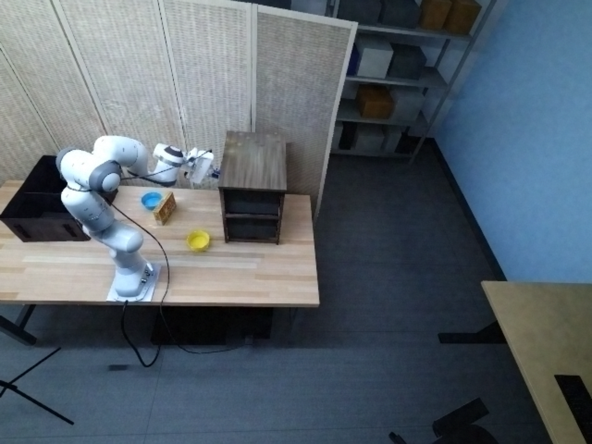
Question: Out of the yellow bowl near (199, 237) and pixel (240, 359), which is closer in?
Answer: The yellow bowl near (199, 237)

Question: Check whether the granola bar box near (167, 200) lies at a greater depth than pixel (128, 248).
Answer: Yep

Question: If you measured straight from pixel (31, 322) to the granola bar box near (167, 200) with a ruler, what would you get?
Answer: 1.38 m

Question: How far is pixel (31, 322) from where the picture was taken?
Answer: 2.10 m

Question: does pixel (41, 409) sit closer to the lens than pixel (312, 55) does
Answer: Nope

